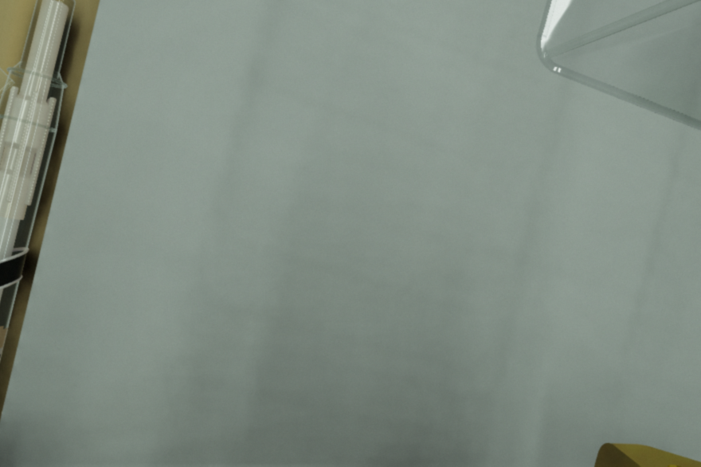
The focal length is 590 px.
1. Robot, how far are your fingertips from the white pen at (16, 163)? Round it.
7 centimetres
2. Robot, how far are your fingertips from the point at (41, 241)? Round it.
7 centimetres
